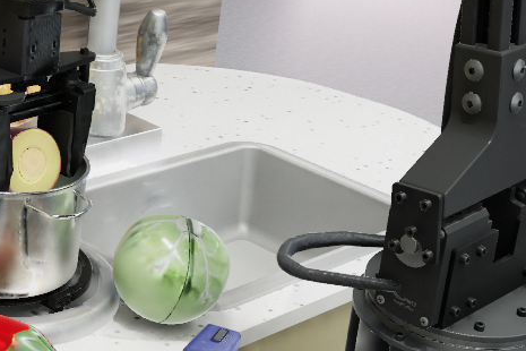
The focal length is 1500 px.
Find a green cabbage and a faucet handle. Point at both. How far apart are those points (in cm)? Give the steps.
Green cabbage: at (161, 245), depth ~ 80.9 cm
Faucet handle: at (145, 61), depth ~ 108.2 cm
Offset across the image ~ 11.1 cm
Depth offset = 108.2 - 80.9 = 27.3 cm
Total distance = sqrt(offset across the image**2 + depth offset**2) = sqrt(11.1**2 + 27.3**2) = 29.5 cm
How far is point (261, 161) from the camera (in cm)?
111.6
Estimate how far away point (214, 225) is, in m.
1.108
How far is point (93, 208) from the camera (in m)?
1.015
